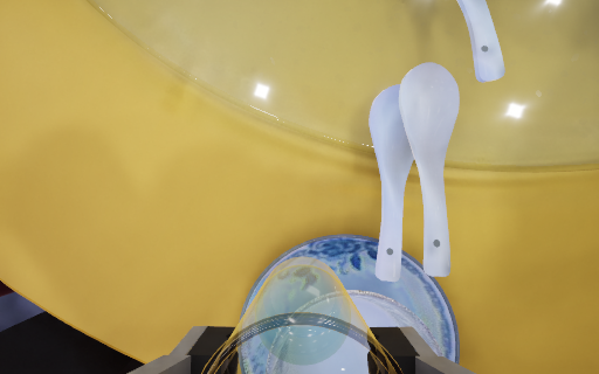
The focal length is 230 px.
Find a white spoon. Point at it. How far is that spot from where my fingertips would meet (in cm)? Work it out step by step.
Where the fingertips would meet: pixel (302, 344), depth ≈ 8.2 cm
White spoon: pixel (429, 89), depth ≈ 15.5 cm
Forward = object depth - fingertip depth = 15.5 - 8.2 = 7.3 cm
Right of the fingertips ≈ 8.5 cm
Down from the fingertips ≈ -12.0 cm
Distance = sqrt(forward^2 + right^2 + down^2) = sqrt(7.3^2 + 8.5^2 + (-12.0)^2) = 16.4 cm
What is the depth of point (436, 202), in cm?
13.6
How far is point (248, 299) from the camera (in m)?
0.178
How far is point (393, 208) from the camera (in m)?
0.151
